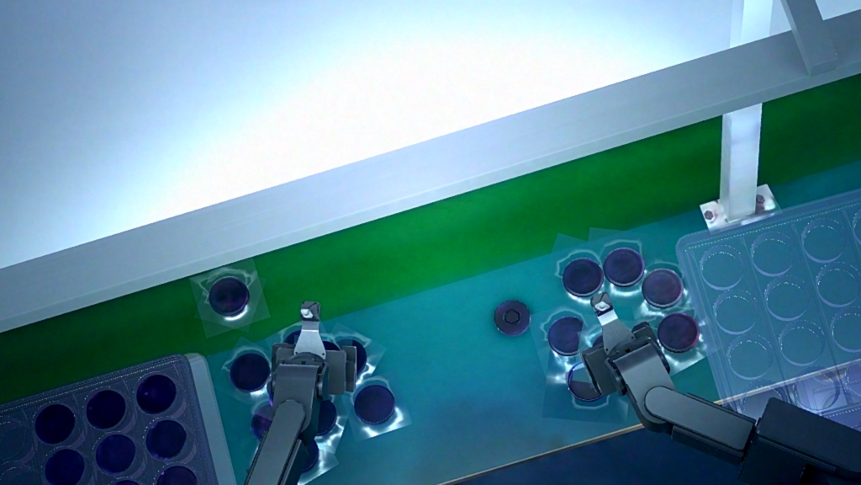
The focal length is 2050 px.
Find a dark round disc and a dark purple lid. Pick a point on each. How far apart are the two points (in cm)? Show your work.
Dark round disc: pixel (379, 391), depth ≈ 310.4 cm
Dark purple lid: pixel (630, 256), depth ≈ 313.4 cm
Difference across the image ≈ 43.3 cm
Depth difference = 313.4 - 310.4 = 3.0 cm
Straight-line distance = sqrt(difference across the image^2 + depth difference^2) = sqrt(43.3^2 + 3.0^2) = 43.4 cm
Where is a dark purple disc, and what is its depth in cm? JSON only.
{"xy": [161, 397], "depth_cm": 310.0}
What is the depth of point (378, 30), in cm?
280.1
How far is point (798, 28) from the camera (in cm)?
220.6
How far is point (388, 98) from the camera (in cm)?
276.5
